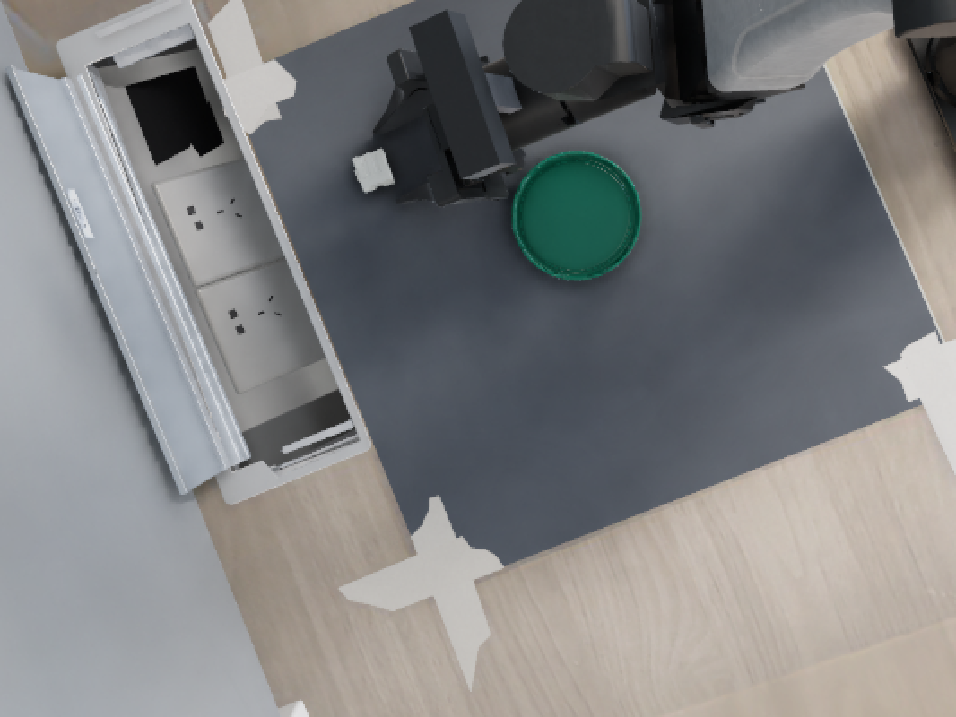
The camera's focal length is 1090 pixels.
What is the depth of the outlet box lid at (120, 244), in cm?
77.6
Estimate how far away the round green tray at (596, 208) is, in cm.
77.4
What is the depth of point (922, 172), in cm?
77.3
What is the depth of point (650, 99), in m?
0.781
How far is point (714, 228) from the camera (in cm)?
77.8
